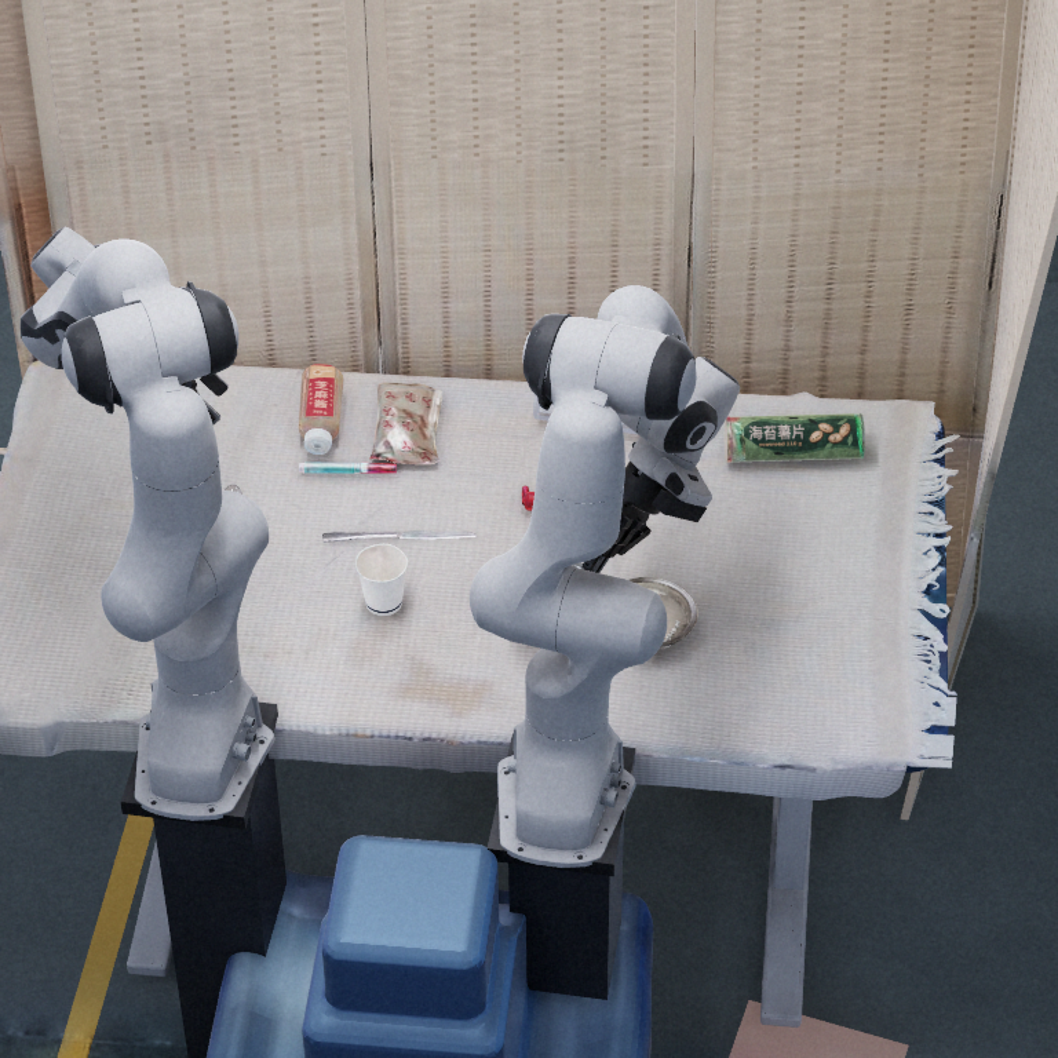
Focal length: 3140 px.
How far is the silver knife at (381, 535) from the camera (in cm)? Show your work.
Real size ≈ 22.3 cm
Edges: (322, 537), (475, 533)
Size in the image = √((475 − 322)² + (537 − 533)²) = 153 px
Distance from the camera = focal length × real size / size in the image = 3140 × 22.3 / 153 = 457.7 cm
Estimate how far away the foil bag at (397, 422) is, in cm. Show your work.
Real size ≈ 9.1 cm
Edges: (376, 422), (436, 424)
Size in the image = √((436 − 376)² + (424 − 422)²) = 60 px
Distance from the camera = focal length × real size / size in the image = 3140 × 9.1 / 60 = 476.2 cm
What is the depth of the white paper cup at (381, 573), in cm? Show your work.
Real size ≈ 10.2 cm
Edges: (381, 544), (381, 615)
Size in the image = 615 − 544 = 71 px
Distance from the camera = focal length × real size / size in the image = 3140 × 10.2 / 71 = 451.1 cm
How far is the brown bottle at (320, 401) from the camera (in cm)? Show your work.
Real size ≈ 6.2 cm
Edges: (300, 399), (341, 403)
Size in the image = √((341 − 300)² + (403 − 399)²) = 41 px
Distance from the camera = focal length × real size / size in the image = 3140 × 6.2 / 41 = 474.8 cm
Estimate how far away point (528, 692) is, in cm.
408.9
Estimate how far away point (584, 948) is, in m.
4.398
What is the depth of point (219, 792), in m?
4.199
